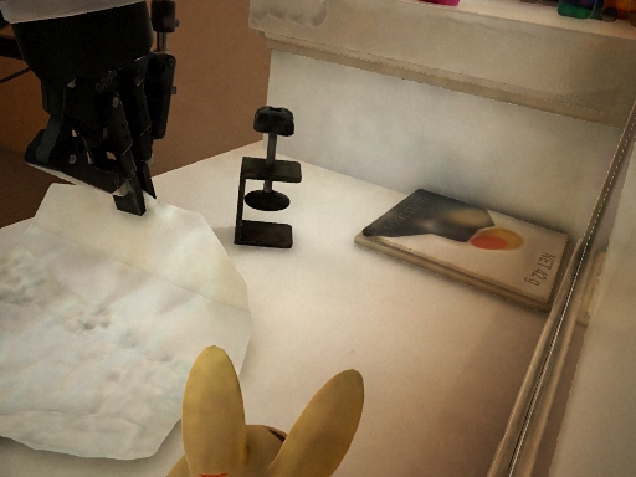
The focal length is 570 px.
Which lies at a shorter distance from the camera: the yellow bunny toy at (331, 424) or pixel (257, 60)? the yellow bunny toy at (331, 424)
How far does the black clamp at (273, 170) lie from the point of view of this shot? about 51.8 centimetres
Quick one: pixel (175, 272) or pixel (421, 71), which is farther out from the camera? pixel (421, 71)
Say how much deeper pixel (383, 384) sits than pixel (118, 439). about 9.0 centimetres
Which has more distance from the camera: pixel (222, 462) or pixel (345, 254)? pixel (345, 254)
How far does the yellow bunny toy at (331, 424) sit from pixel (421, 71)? about 52.6 centimetres
